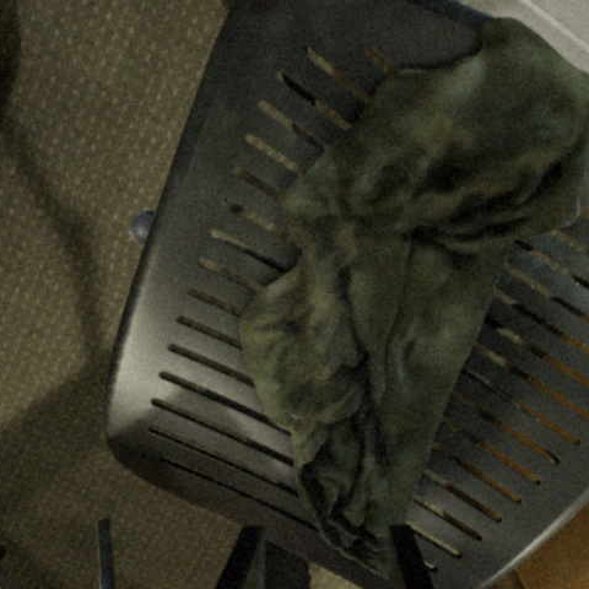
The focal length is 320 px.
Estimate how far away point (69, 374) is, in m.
0.773
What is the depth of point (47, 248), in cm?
71.6
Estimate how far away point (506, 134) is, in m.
0.225
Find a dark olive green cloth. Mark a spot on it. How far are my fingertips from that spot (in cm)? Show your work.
Where the fingertips would meet: at (326, 556), depth ≈ 10.1 cm
Dark olive green cloth: at (486, 150), depth ≈ 22.9 cm
Forward = object depth - fingertip depth = 22.9 - 10.1 = 12.8 cm
Right of the fingertips ≈ 11.3 cm
Down from the fingertips ≈ -18.9 cm
Straight-line distance = √(forward² + right² + down²) = √(12.8² + 11.3² + (-18.9)²) = 25.5 cm
